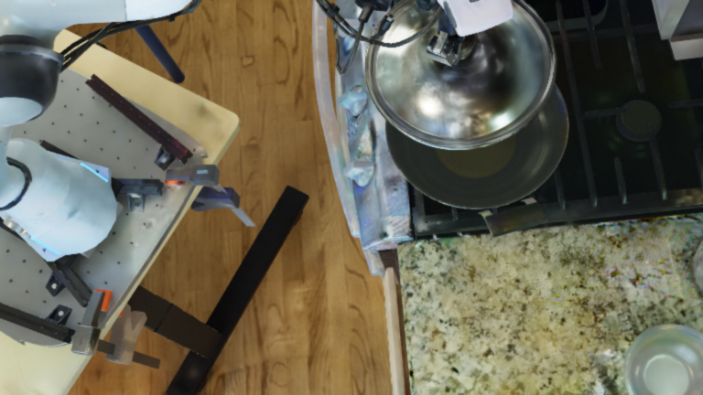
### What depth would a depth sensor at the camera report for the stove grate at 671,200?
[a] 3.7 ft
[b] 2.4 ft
[a] 3.7 ft

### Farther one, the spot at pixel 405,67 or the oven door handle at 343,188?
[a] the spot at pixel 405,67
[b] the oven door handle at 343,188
[b] the oven door handle at 343,188

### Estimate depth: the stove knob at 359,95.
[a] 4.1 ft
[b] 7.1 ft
[a] 4.1 ft

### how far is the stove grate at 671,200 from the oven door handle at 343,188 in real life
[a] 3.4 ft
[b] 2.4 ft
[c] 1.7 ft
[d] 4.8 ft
[c] 1.7 ft

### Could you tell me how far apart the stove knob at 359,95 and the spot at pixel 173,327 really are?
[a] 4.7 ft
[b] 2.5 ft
[b] 2.5 ft

